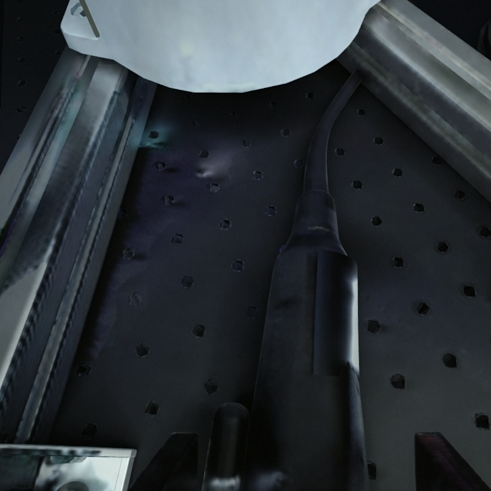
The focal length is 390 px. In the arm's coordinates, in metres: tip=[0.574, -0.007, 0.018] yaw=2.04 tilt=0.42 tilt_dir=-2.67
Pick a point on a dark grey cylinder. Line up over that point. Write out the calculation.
Dark grey cylinder: pixel (323, 400)
Where the gripper would land: (307, 460)
Error right in the picture ≈ 0.006 m
Error up in the picture ≈ 0.017 m
Picture right, in the arm's axes = (cos(yaw), sin(yaw)) = (cos(2.04), sin(2.04)) = (-0.452, 0.892)
Picture up, in the arm's axes = (-sin(yaw), cos(yaw)) = (-0.892, -0.452)
Move = error right · picture right + error up · picture up = 0.006 · (-0.452, 0.892) + 0.017 · (-0.892, -0.452) = (-0.018, -0.002) m
Target = tip + move = (0.574, -0.007) + (-0.018, -0.002) = (0.556, -0.009) m
Length of the move = √((-0.018)² + (-0.002)²) = 0.018 m
Lined up before moving (within 0.02 m)? 0.018 < 0.02, so yes
